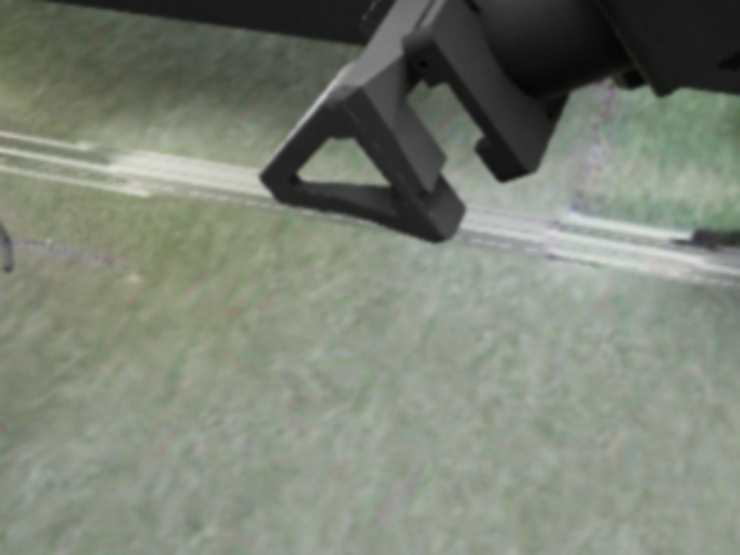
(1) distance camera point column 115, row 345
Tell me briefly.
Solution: 161 cm.
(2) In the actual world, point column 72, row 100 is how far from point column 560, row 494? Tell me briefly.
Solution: About 113 cm apart.
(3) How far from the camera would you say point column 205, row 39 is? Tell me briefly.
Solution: Roughly 227 cm.
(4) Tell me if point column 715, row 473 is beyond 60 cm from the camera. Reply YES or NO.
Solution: YES
